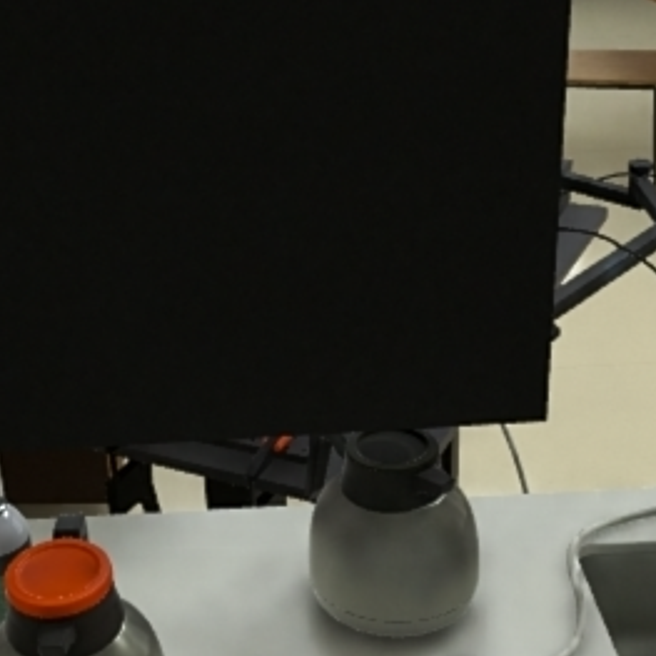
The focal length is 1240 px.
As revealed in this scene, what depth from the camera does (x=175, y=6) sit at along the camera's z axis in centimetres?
53.7

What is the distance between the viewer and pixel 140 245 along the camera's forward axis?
58.3 centimetres

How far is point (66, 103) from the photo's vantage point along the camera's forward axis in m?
0.551

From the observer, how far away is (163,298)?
0.596m

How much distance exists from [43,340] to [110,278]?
4.8 centimetres

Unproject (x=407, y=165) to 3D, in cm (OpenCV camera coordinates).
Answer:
(3.5, -7.4, 57.6)

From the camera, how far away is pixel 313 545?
1.225m

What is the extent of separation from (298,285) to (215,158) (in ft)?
0.244

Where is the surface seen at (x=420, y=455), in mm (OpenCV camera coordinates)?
(85, 121, 1189)

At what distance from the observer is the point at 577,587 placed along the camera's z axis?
1.262m

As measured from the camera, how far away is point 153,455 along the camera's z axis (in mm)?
1668

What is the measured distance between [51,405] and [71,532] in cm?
49.4

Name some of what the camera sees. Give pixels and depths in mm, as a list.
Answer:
- large steel coffee pot [397, 532]: 1167 mm

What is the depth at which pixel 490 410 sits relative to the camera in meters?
0.635

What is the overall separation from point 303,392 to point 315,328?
36mm
